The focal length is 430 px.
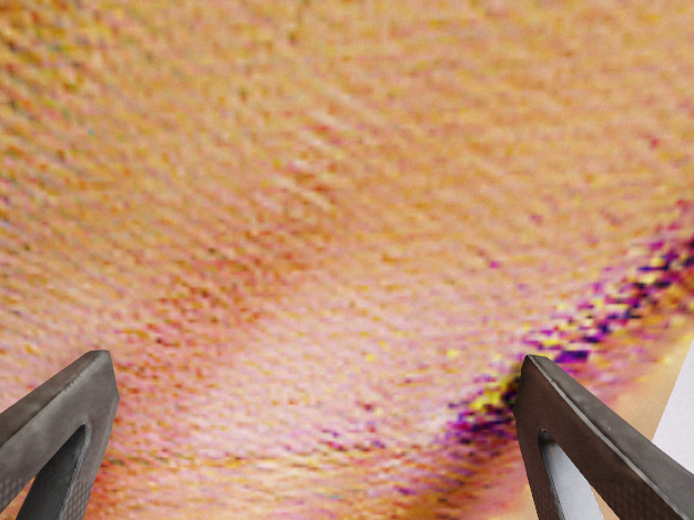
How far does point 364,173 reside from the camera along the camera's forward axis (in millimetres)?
79

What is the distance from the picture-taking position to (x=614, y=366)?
0.104 metres

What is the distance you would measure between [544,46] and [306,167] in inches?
1.80

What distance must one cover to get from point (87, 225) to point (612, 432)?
0.334 ft

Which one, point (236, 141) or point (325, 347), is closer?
point (236, 141)

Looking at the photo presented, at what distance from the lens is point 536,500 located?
9.9 cm

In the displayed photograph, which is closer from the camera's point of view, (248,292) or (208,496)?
(248,292)

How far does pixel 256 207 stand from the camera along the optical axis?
0.081m

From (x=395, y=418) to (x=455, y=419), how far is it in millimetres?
14

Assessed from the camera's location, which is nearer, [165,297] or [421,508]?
[165,297]

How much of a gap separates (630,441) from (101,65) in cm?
10.8

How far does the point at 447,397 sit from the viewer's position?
0.106 m

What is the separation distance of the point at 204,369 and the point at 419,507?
0.070 meters

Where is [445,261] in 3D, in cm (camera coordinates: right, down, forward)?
(2.0, -0.1, 8.9)

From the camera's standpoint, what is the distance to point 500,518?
0.128 metres

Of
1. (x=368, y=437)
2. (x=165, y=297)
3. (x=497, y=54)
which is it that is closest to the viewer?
(x=497, y=54)

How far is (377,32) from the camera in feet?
0.220

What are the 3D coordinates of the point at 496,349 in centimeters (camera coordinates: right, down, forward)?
(3.2, 1.9, 10.0)

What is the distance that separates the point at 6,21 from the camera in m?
0.063

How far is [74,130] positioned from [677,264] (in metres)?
0.120

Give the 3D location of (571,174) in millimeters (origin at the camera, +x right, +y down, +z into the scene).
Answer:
(42, -17, 81)

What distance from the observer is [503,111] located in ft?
0.244

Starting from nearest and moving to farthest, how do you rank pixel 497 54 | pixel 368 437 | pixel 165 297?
pixel 497 54, pixel 165 297, pixel 368 437
